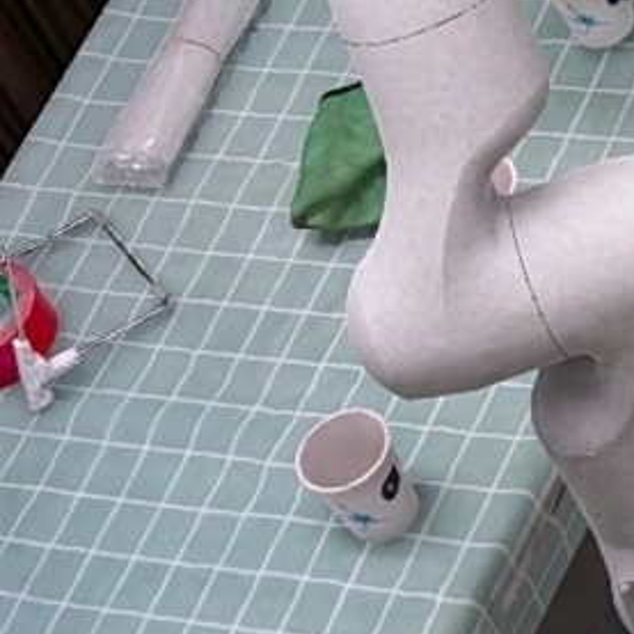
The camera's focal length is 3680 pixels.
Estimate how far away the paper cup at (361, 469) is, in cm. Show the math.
Physical size ≈ 10.1 cm
Edge pixels: (316, 424), (413, 521)
Size in pixels = √((413 - 316)² + (521 - 424)²) = 137 px
Distance from the camera = focal length · physical size / size in pixels = 3680 · 10.1 / 137 = 271.3 cm
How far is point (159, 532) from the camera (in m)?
2.78
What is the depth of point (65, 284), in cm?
299.8
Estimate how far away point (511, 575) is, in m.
2.67
